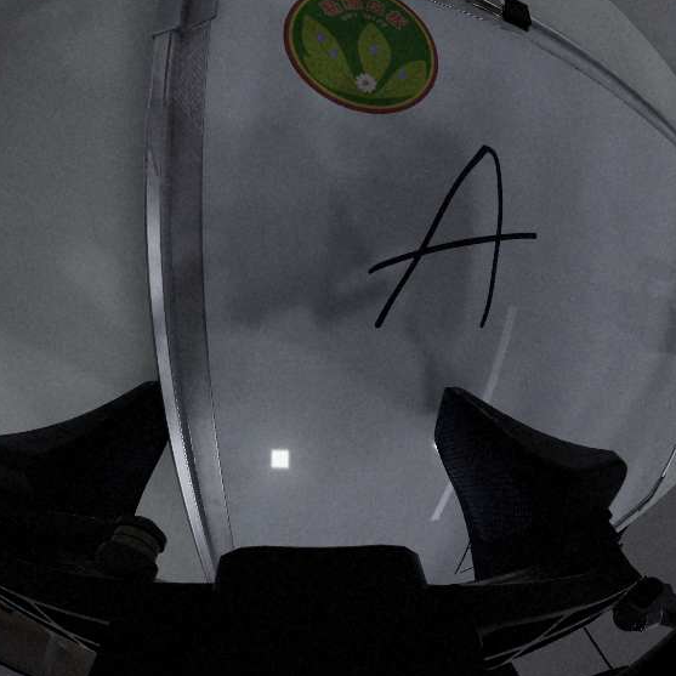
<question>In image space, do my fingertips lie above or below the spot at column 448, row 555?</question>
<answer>The fingertips appear above the spot at column 448, row 555 in the photo.</answer>
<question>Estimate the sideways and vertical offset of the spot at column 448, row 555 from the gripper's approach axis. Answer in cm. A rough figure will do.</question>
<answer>It's 9 cm right and 13 cm down in the gripper's frame.</answer>
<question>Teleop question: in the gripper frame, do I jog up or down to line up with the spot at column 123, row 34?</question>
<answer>For pointing at the spot at column 123, row 34, the required vertical shift in gripper coordinates is up.</answer>
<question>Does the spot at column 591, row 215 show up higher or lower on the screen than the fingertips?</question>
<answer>The spot at column 591, row 215 is higher in the picture.</answer>
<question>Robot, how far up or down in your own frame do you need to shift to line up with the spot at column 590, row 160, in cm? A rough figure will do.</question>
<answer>I'd say 10 cm up.</answer>
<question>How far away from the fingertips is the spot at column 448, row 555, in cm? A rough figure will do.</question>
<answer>I estimate 16 cm.</answer>
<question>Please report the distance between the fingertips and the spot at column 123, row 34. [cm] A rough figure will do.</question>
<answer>Around 16 cm to the spot at column 123, row 34.</answer>
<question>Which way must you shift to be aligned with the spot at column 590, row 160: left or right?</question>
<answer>Right, as far as I can tell.</answer>
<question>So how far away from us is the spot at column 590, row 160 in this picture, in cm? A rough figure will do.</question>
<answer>Approximately 11 cm.</answer>
